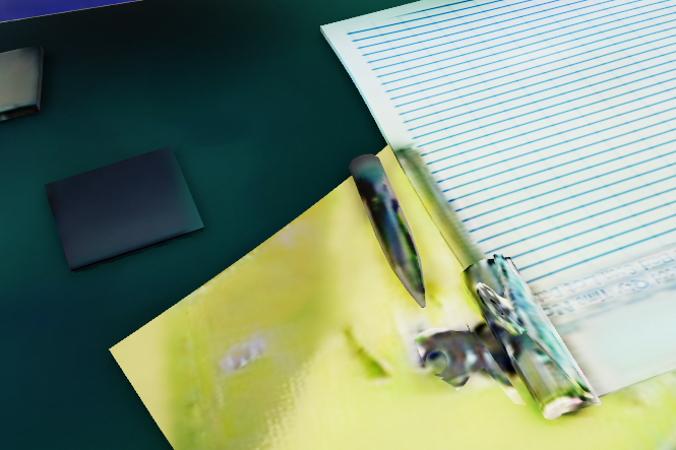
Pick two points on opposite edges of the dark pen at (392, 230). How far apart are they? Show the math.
Actual size ~ 1.4 cm
Edge pixels: (376, 238), (408, 224)
Size in the image = sqrt((408 - 376)**2 + (238 - 224)**2) = 35 px
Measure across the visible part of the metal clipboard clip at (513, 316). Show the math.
Actual size ~ 5.5 cm
Edge pixels: (479, 261), (573, 410)
Size in the image = sqrt((573 - 479)**2 + (410 - 261)**2) = 176 px
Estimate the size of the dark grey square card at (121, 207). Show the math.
Actual size ~ 5.7 cm
Edge pixels: (56, 228), (188, 186)
Size in the image = sqrt((188 - 56)**2 + (228 - 186)**2) = 139 px
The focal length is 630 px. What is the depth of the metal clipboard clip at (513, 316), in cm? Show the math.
Depth = focal length * actual size / size in the image = 630 * 5.5 / 176 = 19.7 cm
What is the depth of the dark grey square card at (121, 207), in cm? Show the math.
Depth = focal length * actual size / size in the image = 630 * 5.7 / 139 = 25.8 cm
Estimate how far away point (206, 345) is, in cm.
22.1
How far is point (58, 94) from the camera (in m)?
0.331
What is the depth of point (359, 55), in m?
0.328
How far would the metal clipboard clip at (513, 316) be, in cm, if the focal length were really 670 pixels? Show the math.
Depth = focal length * actual size / size in the image = 670 * 5.5 / 176 = 20.9 cm
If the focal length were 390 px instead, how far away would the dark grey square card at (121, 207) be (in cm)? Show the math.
Depth = focal length * actual size / size in the image = 390 * 5.7 / 139 = 16.0 cm
